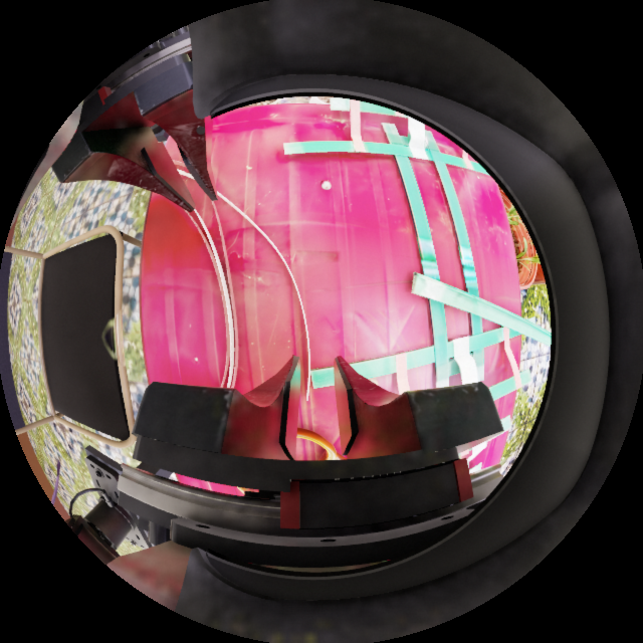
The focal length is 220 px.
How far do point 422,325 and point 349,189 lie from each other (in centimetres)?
14.4

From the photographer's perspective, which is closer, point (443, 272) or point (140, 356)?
point (443, 272)

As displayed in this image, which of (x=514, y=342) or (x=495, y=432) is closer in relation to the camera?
(x=495, y=432)

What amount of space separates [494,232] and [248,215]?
0.921 ft

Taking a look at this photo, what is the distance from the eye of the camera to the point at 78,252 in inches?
11.45

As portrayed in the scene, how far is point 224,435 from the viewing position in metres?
0.030

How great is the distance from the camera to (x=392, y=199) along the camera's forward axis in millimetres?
188

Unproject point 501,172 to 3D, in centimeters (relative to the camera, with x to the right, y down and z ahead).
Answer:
(1.2, -1.0, 0.9)

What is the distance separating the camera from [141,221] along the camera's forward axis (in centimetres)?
61.5

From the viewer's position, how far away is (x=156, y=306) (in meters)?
0.168

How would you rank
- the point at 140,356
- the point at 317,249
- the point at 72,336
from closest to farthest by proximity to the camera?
the point at 317,249 → the point at 72,336 → the point at 140,356

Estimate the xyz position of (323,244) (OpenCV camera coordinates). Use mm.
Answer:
(1, -65, 182)

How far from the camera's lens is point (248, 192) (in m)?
0.172

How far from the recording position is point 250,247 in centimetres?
17.5

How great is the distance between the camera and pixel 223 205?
0.558 ft

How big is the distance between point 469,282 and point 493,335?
6.9cm

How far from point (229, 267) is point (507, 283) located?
12.17 inches
